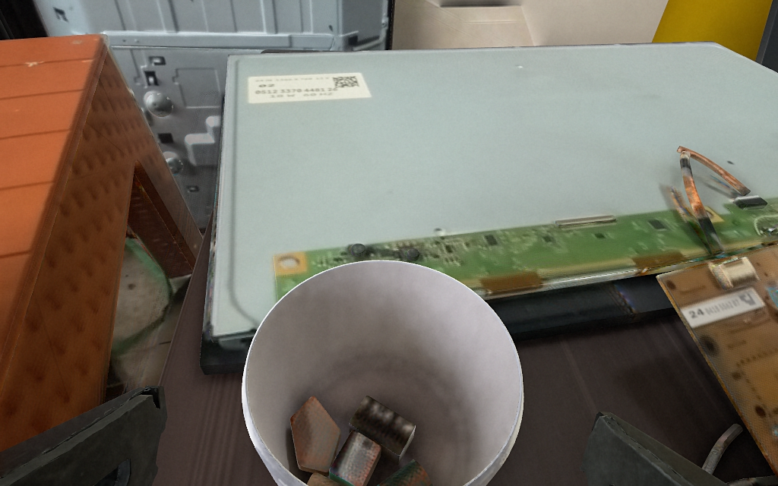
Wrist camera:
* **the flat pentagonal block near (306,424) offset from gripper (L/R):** 27 millimetres to the left
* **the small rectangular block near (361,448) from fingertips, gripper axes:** 7 millimetres to the left, 47 millimetres down, 35 millimetres forward
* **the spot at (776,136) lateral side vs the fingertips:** Right
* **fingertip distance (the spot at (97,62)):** 423 millimetres
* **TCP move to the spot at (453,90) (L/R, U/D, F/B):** 48 millimetres to the right, 42 millimetres up, 303 millimetres forward
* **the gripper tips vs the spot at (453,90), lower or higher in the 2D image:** Lower
